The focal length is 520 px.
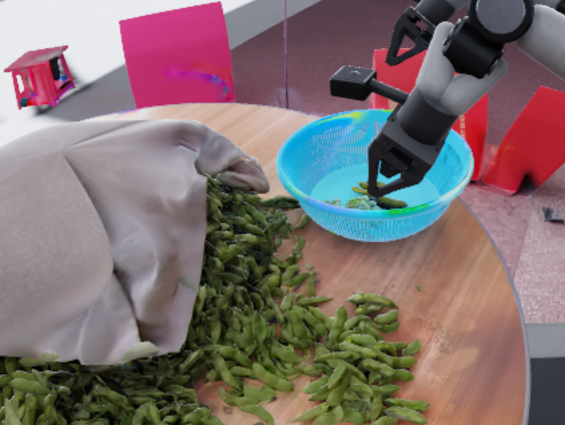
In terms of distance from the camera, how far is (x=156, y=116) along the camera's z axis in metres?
1.112

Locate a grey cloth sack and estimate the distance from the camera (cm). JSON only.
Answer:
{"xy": [107, 281], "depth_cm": 47.1}

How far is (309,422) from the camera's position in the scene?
1.649ft

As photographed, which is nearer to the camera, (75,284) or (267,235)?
(75,284)

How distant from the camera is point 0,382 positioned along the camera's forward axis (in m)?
0.479

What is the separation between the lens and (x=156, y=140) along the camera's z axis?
59.4cm

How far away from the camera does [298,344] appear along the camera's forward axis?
1.858ft

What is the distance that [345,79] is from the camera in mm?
533

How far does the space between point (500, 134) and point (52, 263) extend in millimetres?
2300

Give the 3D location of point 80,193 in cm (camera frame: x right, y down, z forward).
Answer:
(-21.3, -1.7, 52.1)

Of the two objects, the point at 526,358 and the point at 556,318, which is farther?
the point at 556,318

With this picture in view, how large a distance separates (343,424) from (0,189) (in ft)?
1.488

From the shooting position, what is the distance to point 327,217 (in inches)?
26.58

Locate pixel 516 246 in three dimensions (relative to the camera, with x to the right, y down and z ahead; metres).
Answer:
(0.826, 0.132, 1.711)

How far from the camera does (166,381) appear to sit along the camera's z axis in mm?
537

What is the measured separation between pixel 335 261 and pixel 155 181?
0.891ft

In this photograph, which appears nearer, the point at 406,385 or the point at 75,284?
the point at 75,284

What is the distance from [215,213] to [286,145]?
223 mm

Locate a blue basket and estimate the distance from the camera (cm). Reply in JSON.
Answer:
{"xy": [442, 177], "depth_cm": 77.4}
